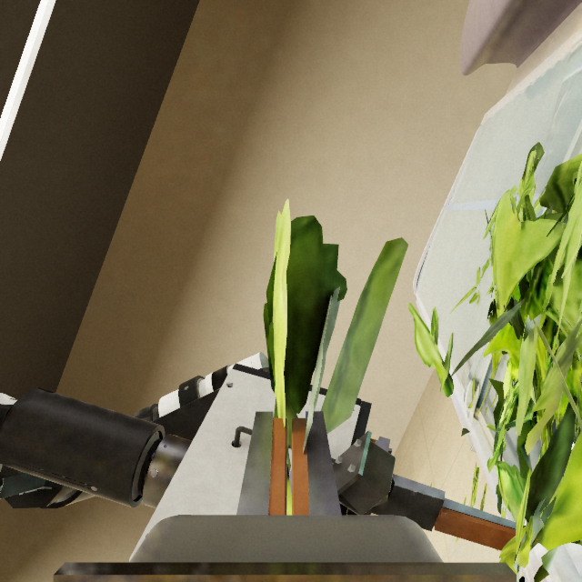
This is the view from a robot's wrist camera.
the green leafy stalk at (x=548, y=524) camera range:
0.247 m
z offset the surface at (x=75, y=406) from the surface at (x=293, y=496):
0.225 m
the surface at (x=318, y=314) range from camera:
0.172 m
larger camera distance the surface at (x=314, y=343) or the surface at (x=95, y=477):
the surface at (x=95, y=477)
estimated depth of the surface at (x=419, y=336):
0.292 m
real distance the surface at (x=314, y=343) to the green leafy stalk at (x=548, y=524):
0.138 m
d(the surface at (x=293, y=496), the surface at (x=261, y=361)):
0.533 m
